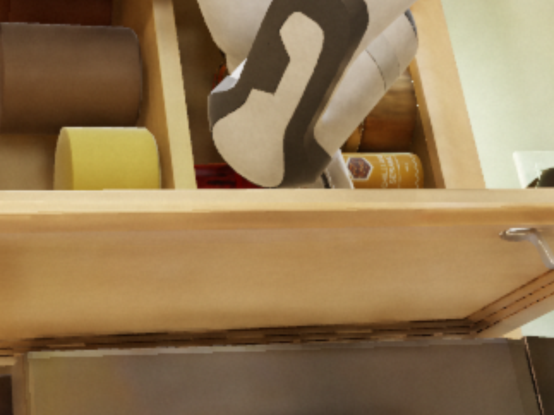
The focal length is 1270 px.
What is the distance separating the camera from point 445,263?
2.742ft

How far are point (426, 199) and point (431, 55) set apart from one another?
530mm

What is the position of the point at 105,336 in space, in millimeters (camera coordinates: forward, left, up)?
(925, 124, -93)

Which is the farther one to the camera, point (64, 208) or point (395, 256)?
point (395, 256)

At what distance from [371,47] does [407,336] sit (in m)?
0.245

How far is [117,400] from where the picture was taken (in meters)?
0.862

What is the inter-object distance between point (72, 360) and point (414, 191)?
0.292m

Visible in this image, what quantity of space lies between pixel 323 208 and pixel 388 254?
5.12 inches

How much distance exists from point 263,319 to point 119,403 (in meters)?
0.131

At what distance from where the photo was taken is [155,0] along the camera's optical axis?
3.885 feet

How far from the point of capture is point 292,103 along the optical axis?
840 millimetres

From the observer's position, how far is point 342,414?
0.906 meters

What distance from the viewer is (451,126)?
117.8 cm

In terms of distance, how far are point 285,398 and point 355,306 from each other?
8.6cm

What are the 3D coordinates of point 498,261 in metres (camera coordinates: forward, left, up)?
(0.848, -0.148, -0.036)

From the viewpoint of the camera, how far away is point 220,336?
0.960 m

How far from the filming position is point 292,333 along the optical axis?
97.8 centimetres

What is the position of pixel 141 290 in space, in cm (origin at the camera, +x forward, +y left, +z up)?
(81.3, 8.6, -5.3)

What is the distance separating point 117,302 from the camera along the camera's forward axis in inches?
32.90
